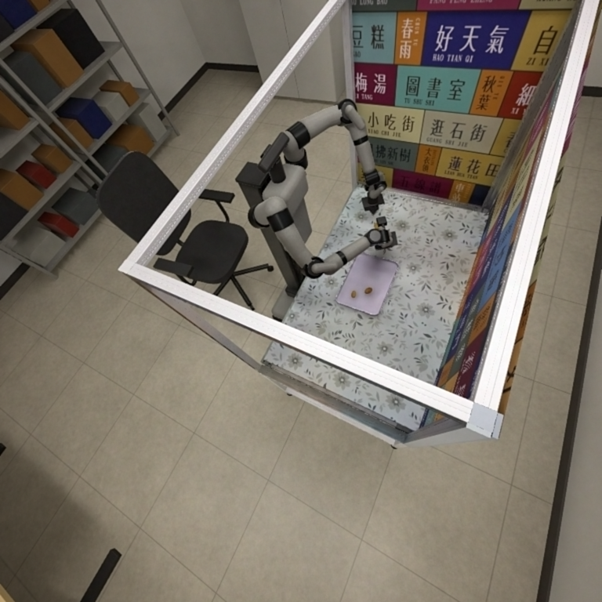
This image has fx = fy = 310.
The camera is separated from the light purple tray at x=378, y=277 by 1.5m.
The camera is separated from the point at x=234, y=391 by 2.1m.
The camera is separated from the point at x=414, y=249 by 1.5m.
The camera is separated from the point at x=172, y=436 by 2.1m.
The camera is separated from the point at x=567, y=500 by 1.5m.
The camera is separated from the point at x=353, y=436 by 1.9m.
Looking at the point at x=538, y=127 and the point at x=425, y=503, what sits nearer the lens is the point at x=538, y=127.
